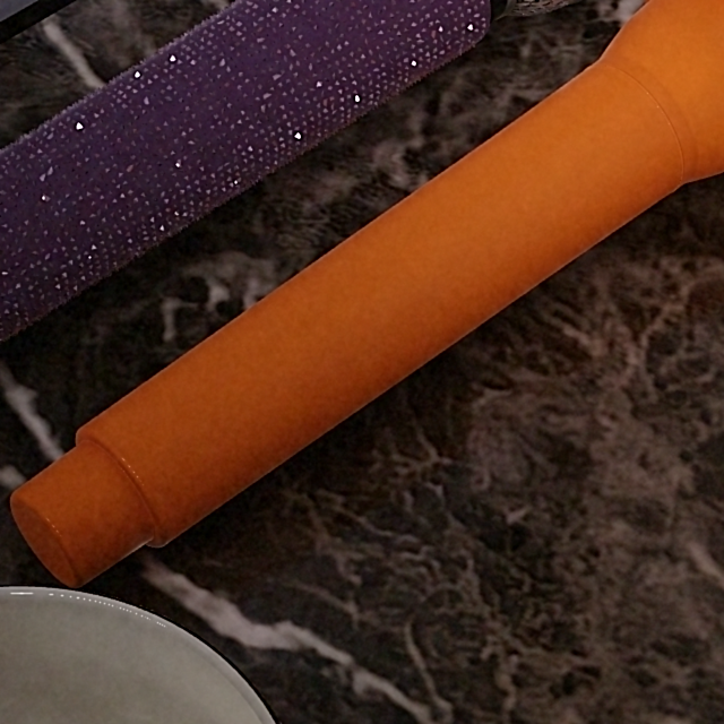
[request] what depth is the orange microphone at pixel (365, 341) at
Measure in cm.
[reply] 58 centimetres, roughly.
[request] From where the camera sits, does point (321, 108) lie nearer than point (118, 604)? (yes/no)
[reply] No
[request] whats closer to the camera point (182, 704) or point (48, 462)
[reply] Point (182, 704) is nearer.
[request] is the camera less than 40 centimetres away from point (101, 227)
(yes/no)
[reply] No
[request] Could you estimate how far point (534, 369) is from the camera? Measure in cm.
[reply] Its depth is about 61 centimetres.
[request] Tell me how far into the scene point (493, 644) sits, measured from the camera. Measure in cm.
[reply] Depth: 56 centimetres.
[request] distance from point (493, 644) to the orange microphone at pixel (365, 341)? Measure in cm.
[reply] It's about 7 centimetres.
